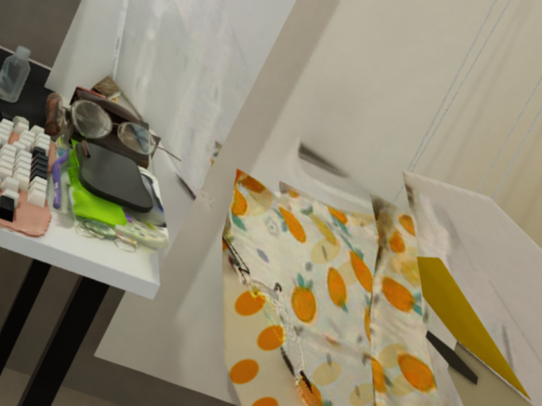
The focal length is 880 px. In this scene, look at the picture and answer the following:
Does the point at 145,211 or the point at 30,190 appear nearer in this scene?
the point at 30,190

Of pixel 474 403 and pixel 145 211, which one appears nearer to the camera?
pixel 145 211

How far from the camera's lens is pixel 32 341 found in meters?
1.608

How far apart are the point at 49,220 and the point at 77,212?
0.040 metres

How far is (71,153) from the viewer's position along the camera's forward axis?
1031 mm

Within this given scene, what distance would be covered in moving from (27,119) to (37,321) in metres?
0.605

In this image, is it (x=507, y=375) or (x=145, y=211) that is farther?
(x=507, y=375)

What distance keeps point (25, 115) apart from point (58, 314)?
23.16 inches

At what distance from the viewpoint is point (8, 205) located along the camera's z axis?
812mm

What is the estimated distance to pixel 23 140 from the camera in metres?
0.988

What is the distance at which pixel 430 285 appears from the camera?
125.3 cm

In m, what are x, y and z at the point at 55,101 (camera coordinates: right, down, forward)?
(-0.283, -0.133, 1.144)

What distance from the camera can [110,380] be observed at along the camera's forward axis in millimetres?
1667

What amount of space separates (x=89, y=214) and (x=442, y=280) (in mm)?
567

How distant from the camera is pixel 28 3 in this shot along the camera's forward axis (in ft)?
4.544

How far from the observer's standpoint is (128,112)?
3.913 ft

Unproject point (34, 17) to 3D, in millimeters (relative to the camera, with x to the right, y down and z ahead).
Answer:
(-377, -297, 1394)
